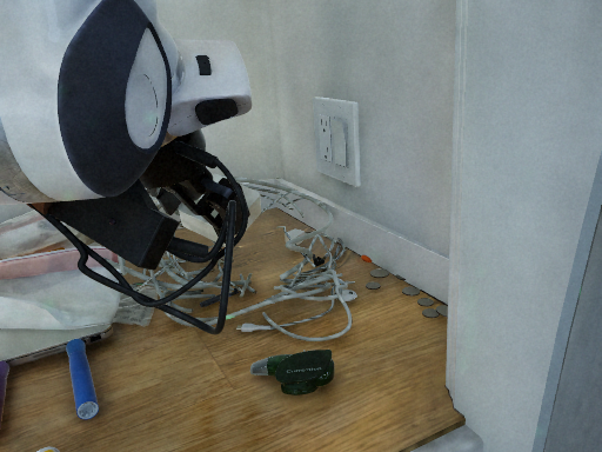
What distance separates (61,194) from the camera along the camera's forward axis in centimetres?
26.5

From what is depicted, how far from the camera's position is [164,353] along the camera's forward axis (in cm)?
53.3

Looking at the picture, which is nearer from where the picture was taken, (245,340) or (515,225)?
(515,225)

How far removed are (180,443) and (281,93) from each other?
2.007ft

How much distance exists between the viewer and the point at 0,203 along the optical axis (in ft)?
0.906

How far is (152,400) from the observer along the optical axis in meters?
0.463

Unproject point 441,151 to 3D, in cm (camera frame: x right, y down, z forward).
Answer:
(14.9, -7.9, 54.5)

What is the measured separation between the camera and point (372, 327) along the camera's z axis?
0.551 metres

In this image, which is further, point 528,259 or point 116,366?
point 116,366

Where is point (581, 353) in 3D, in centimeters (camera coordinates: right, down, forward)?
(5.3, 2.4, 9.7)

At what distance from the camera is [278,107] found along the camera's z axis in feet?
2.944

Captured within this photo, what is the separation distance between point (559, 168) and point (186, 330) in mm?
422

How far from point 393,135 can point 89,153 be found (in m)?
0.432

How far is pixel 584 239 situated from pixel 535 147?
23.2cm

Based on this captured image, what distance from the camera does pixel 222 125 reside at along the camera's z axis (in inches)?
34.91

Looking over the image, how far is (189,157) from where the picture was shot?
39.9 centimetres
